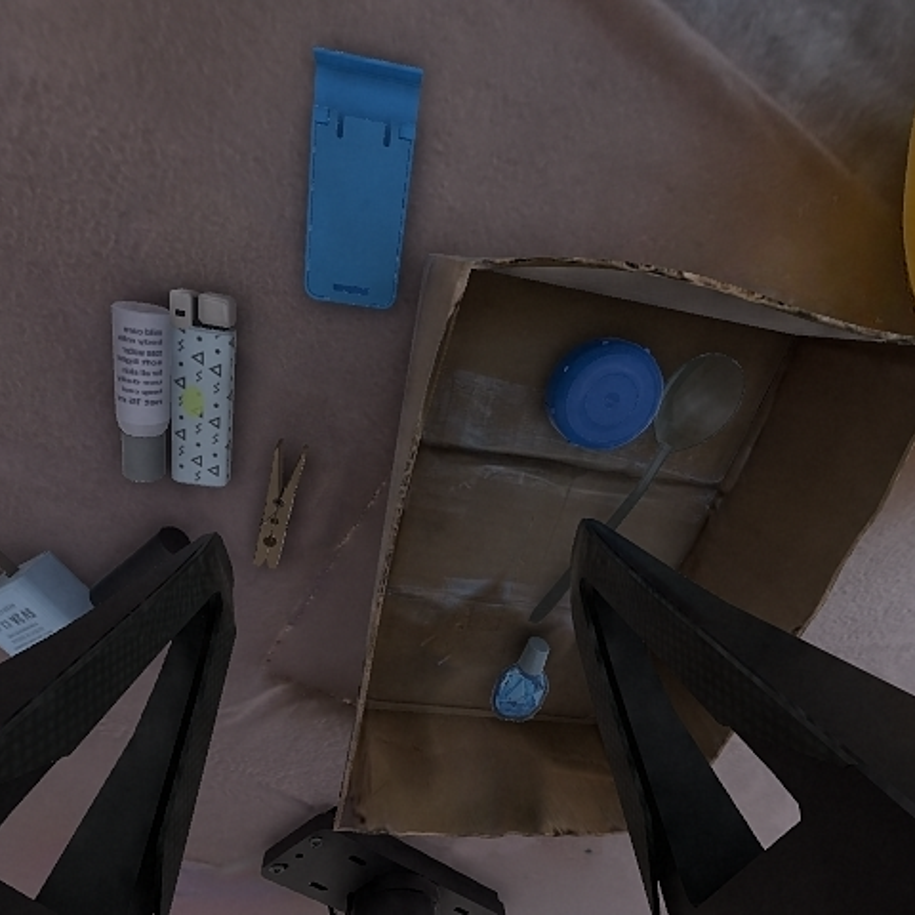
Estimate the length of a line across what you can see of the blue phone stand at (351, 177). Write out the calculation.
True span ≈ 3.7 cm
Edge pixels: (309, 172), (409, 184)
Span in the image = √((409 - 309)² + (184 - 172)²) = 101 px
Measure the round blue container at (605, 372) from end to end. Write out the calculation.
True span ≈ 4.9 cm
Edge pixels: (553, 426), (653, 360)
Span in the image = √((653 - 553)² + (426 - 360)²) = 120 px
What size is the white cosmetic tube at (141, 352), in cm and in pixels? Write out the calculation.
True span ≈ 5.2 cm
Edge pixels: (140, 303), (145, 436)
Span in the image = √((145 - 140)² + (436 - 303)²) = 133 px
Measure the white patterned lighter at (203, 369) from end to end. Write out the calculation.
True span ≈ 8.2 cm
Edge pixels: (203, 293), (203, 486)
Span in the image = 486 - 293 = 193 px
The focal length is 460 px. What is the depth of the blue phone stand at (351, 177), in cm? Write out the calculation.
Distance from the camera = focal length × true span / span in the image = 460 × 3.7 / 101 = 16.9 cm
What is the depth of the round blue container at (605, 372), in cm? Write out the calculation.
Distance from the camera = focal length × true span / span in the image = 460 × 4.9 / 120 = 18.8 cm
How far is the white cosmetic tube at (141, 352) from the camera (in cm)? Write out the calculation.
Distance from the camera = focal length × true span / span in the image = 460 × 5.2 / 133 = 18.0 cm
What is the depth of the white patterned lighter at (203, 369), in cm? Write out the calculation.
Distance from the camera = focal length × true span / span in the image = 460 × 8.2 / 193 = 19.5 cm
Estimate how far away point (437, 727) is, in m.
0.281
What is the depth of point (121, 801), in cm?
7.4
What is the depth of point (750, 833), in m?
0.071
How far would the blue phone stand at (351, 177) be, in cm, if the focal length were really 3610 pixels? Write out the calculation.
Distance from the camera = focal length × true span / span in the image = 3610 × 3.7 / 101 = 132.2 cm
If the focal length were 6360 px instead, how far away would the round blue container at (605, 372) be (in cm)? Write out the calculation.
Distance from the camera = focal length × true span / span in the image = 6360 × 4.9 / 120 = 259.7 cm
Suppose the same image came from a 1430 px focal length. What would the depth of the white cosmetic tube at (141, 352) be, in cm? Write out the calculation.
Distance from the camera = focal length × true span / span in the image = 1430 × 5.2 / 133 = 55.9 cm
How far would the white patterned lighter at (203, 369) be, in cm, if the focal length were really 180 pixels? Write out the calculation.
Distance from the camera = focal length × true span / span in the image = 180 × 8.2 / 193 = 7.6 cm
